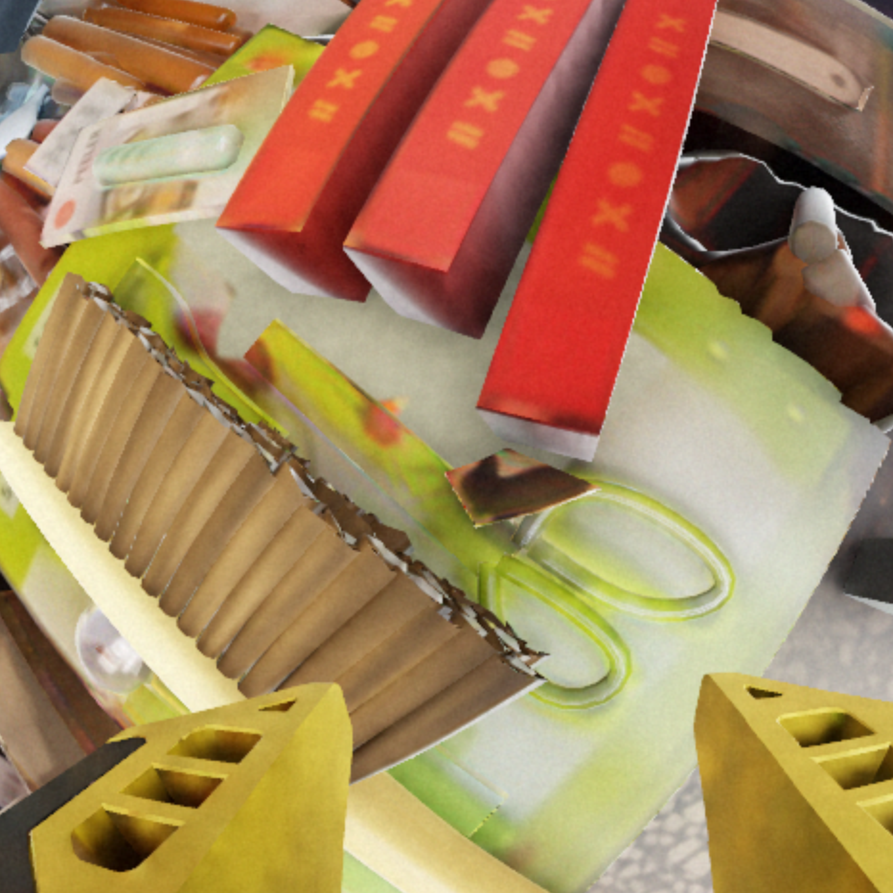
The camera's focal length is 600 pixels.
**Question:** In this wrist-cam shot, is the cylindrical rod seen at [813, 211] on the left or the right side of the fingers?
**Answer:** Right.

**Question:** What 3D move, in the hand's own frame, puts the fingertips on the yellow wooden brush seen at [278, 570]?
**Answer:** 6.4cm to the left, then 1.1cm down, then 5.6cm forward.

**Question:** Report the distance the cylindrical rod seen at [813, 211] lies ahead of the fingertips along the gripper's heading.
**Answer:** 10.4cm.

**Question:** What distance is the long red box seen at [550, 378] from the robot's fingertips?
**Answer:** 6.8cm.

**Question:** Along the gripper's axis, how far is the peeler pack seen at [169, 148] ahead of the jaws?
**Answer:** 15.5cm.

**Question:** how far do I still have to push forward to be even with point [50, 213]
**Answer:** 17.0cm.

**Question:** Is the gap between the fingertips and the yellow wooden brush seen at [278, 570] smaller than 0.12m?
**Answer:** Yep.

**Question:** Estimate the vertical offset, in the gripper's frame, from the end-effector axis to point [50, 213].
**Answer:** 10.5cm up.

